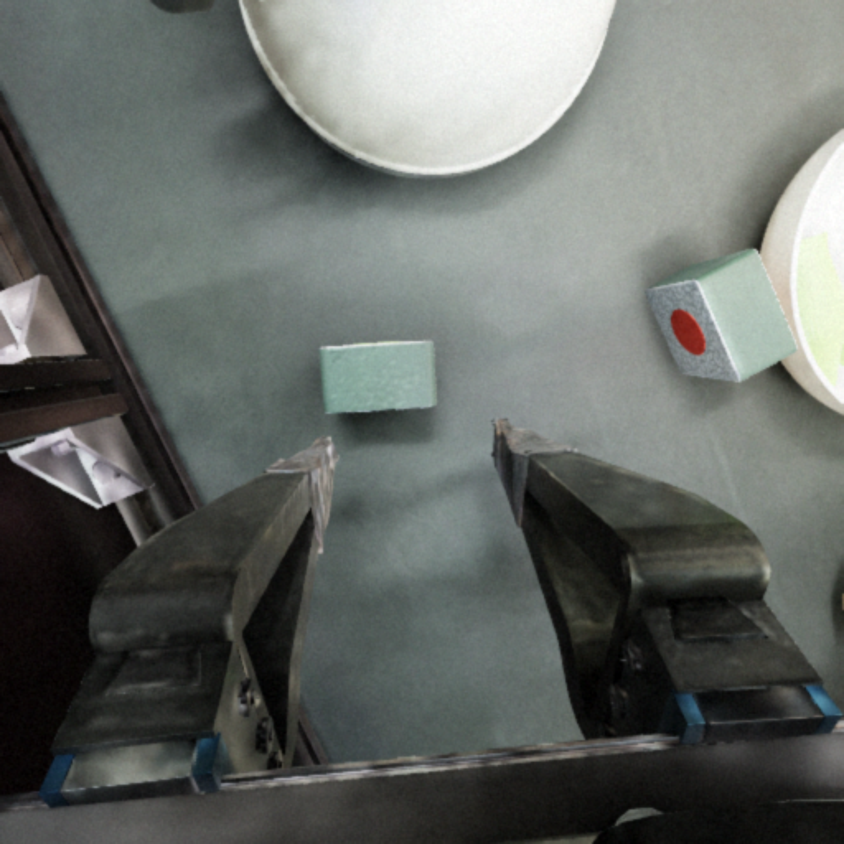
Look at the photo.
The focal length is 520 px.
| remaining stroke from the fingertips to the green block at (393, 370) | 2.3 centimetres |
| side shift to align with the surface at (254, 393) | Left 6.0 centimetres |
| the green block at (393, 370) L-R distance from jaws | Left 0.6 centimetres |
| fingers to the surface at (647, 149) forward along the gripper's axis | 9.0 centimetres |
